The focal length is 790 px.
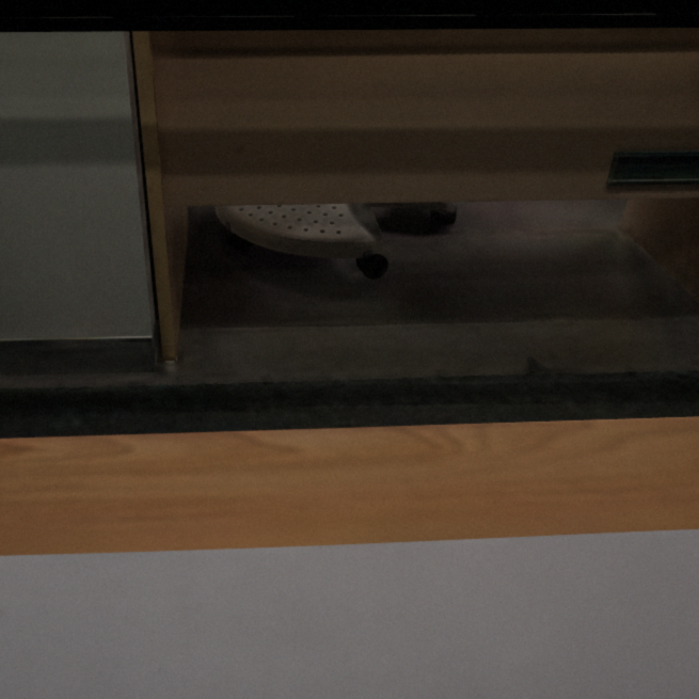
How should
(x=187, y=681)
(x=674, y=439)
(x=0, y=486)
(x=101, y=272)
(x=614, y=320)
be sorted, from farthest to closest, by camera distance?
(x=614, y=320) > (x=101, y=272) > (x=674, y=439) > (x=0, y=486) > (x=187, y=681)

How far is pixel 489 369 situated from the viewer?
154.1 cm

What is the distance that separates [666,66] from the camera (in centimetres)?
131.9

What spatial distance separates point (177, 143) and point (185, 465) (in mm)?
996

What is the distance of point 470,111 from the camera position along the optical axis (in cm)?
131.2

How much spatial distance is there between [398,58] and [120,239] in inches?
21.38

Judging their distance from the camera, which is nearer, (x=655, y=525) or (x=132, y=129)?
(x=655, y=525)

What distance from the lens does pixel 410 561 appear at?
308 millimetres

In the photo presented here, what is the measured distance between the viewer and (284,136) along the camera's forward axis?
4.225 feet

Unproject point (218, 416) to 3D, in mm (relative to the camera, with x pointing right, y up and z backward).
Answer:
(-230, -118, -1360)

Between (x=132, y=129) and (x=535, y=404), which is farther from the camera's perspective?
(x=535, y=404)

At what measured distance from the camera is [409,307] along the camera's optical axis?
5.656ft

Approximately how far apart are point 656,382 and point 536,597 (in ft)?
4.366

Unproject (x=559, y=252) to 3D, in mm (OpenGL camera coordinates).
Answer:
(513, 240, -1993)

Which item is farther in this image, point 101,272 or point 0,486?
point 101,272

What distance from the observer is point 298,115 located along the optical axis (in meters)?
1.273

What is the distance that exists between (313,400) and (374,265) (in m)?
0.493

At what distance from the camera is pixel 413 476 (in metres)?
0.382

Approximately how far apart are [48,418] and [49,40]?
24.37 inches

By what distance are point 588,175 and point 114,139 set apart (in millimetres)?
807

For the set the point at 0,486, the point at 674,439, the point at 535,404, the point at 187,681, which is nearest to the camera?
the point at 187,681

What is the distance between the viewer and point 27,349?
1.402 meters

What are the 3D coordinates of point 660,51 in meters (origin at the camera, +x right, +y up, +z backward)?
(0.492, 0.476, -1.304)
